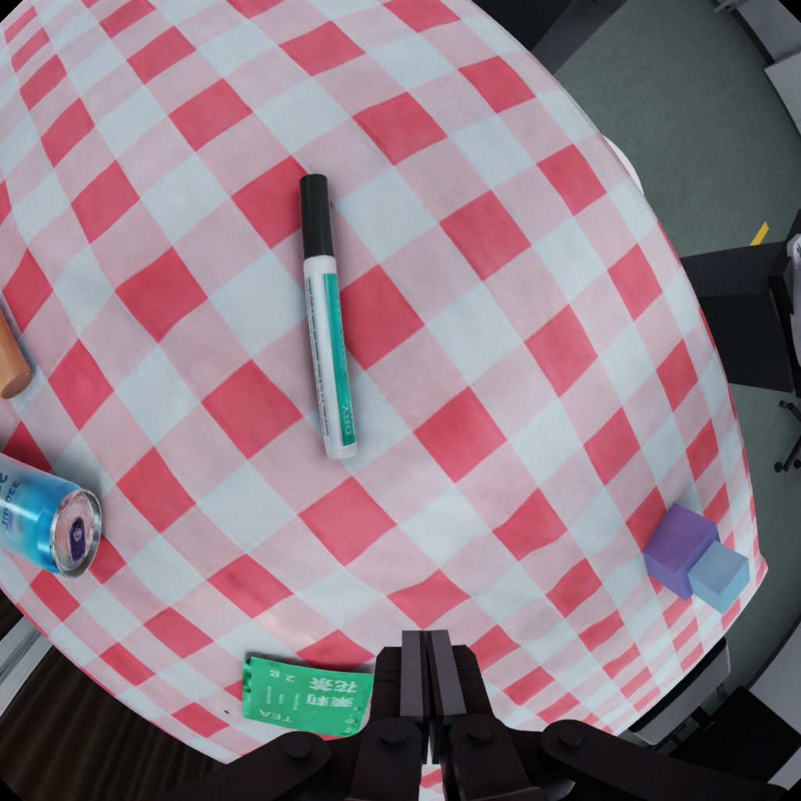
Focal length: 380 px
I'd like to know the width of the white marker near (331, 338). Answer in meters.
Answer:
0.016 m
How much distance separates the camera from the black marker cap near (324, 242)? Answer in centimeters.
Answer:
16.9 cm
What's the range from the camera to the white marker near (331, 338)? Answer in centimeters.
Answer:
17.5 cm
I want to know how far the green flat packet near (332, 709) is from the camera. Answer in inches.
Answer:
8.5 in
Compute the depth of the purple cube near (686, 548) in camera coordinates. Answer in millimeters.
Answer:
210 mm
